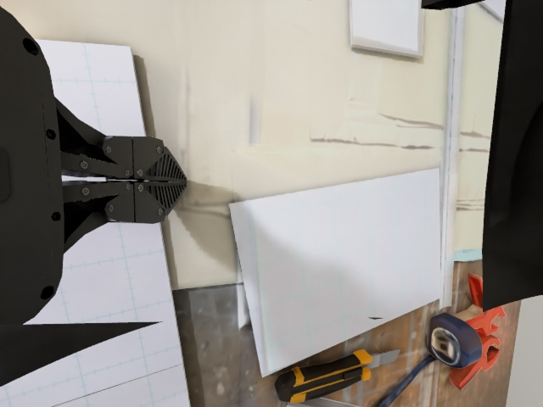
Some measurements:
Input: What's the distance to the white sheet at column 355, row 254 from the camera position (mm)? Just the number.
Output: 272
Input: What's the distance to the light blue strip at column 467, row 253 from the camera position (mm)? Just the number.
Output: 350
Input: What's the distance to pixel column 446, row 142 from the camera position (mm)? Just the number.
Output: 304
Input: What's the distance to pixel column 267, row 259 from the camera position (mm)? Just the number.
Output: 235
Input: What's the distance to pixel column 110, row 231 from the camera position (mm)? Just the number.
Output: 185
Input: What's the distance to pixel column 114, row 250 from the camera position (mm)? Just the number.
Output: 187
